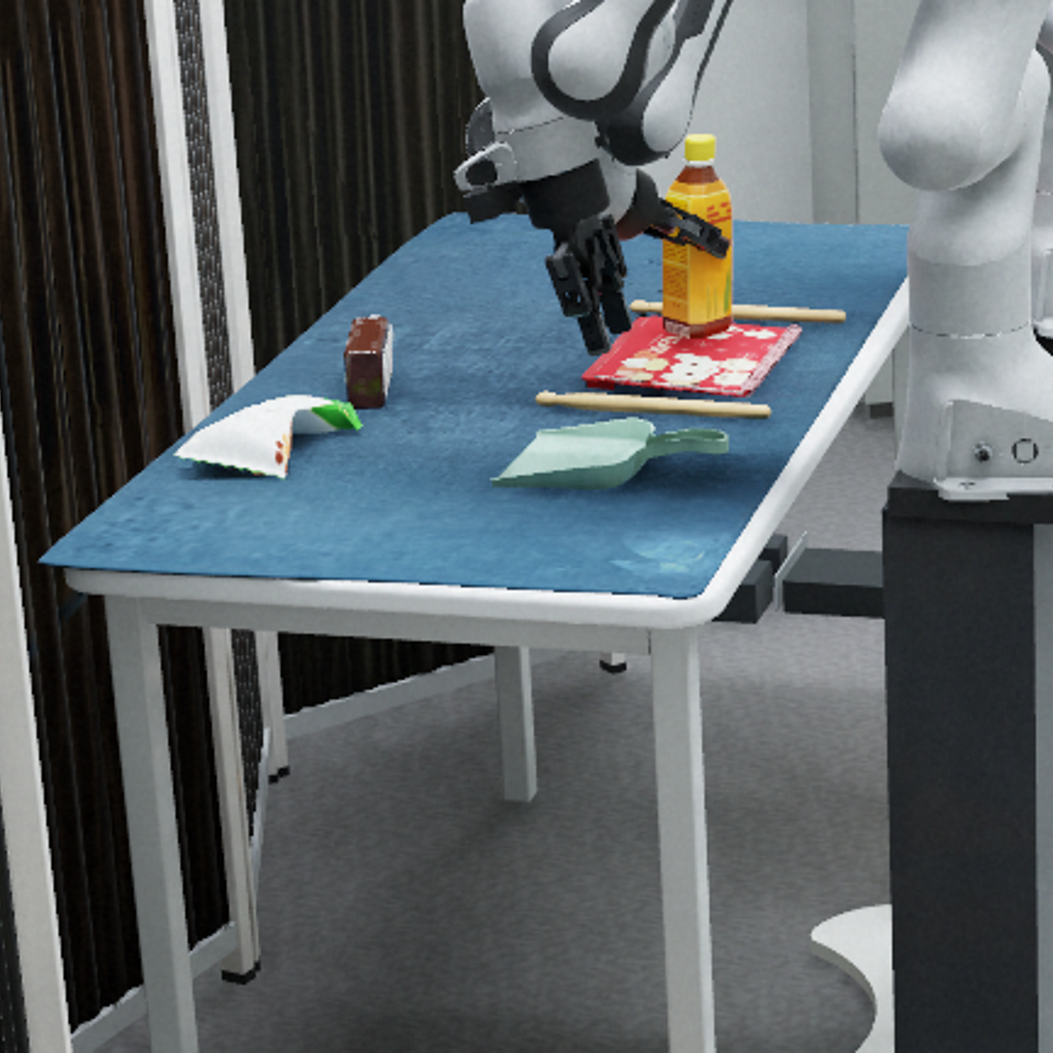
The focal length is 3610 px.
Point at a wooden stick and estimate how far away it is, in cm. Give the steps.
Pixel: (717, 408)
Edge pixels: (536, 398), (770, 413)
Apparent size = √((770 - 536)² + (413 - 398)²) = 234 px
Physical size ≈ 23.6 cm
Distance = focal length · physical size / apparent size = 3610 · 23.6 / 234 = 364.1 cm
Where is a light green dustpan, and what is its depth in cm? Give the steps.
Pixel: (566, 457)
Edge pixels: (507, 469), (728, 437)
Apparent size = √((728 - 507)² + (469 - 437)²) = 223 px
Physical size ≈ 21.1 cm
Distance = focal length · physical size / apparent size = 3610 · 21.1 / 223 = 341.6 cm
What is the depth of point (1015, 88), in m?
3.109
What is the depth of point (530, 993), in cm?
394.1
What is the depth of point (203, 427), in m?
3.522
